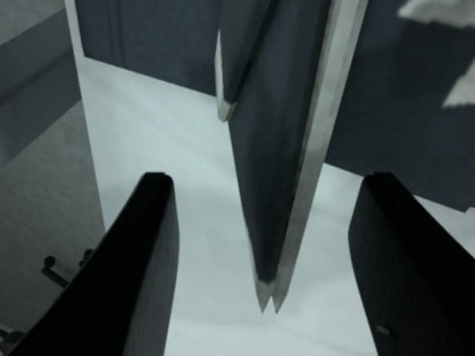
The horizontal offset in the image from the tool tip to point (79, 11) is 6.2 centimetres left.
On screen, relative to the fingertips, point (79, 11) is higher.
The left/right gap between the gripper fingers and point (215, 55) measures 1.3 centimetres left.
